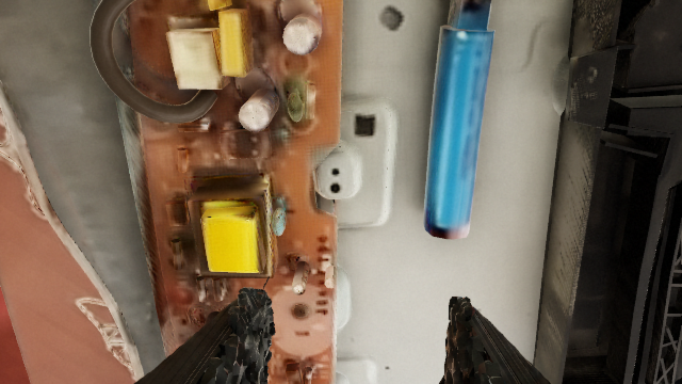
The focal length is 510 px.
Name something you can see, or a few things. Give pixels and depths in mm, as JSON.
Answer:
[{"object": "blue cylinder", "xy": [461, 111], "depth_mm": 169}]

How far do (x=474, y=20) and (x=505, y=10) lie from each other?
0.081ft

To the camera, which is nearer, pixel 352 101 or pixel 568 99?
pixel 568 99

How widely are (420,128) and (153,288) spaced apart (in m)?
0.12

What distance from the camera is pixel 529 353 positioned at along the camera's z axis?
235mm

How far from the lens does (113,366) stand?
0.824 feet

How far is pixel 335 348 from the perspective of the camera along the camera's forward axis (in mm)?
216

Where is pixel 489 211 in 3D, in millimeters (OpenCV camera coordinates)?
(60, 8, 207)

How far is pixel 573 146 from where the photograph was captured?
180mm

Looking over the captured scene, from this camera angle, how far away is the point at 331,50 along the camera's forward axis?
167 mm

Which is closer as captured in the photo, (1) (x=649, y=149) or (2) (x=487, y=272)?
(1) (x=649, y=149)

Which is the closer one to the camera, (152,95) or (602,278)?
(152,95)

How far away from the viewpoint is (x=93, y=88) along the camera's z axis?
0.639 ft

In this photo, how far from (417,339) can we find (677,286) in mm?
105

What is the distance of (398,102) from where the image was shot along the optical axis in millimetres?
190

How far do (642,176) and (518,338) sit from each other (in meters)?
0.09

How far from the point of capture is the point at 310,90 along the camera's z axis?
0.17 meters

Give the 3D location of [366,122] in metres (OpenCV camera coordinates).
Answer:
(0.009, -0.026, 0.190)
